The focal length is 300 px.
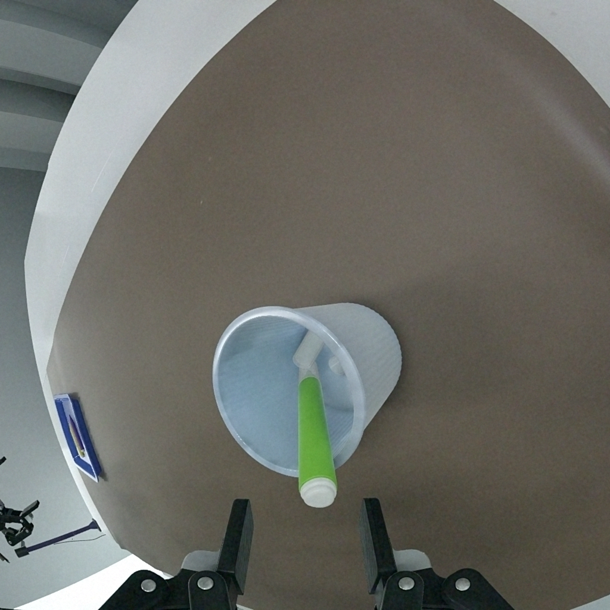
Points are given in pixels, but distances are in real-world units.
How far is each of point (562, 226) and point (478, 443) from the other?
16.1cm

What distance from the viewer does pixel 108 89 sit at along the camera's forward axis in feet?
1.60

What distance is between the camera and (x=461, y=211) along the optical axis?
0.568 feet

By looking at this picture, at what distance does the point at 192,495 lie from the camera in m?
0.36

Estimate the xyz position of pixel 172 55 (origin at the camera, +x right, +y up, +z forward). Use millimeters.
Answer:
(-223, 420, 339)

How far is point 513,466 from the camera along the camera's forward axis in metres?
0.16

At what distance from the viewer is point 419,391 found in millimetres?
196

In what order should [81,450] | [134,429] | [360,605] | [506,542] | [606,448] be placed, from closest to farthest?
[606,448] < [506,542] < [360,605] < [134,429] < [81,450]

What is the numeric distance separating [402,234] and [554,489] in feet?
0.77

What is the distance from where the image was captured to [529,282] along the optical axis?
15.4 cm

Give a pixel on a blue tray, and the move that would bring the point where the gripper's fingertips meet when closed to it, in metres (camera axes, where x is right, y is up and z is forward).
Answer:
(63, 406), offset (-0.849, -0.270, 0.653)

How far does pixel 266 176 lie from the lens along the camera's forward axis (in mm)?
251

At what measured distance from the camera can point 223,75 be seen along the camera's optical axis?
275mm

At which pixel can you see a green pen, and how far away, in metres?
(323, 492), 0.097 metres

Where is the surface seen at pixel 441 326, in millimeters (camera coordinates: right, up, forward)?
(92, -14, 186)

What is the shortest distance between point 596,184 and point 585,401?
148 millimetres

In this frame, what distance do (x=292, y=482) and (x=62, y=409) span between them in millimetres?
993

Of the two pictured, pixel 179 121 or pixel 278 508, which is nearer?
pixel 278 508

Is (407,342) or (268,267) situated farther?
(268,267)
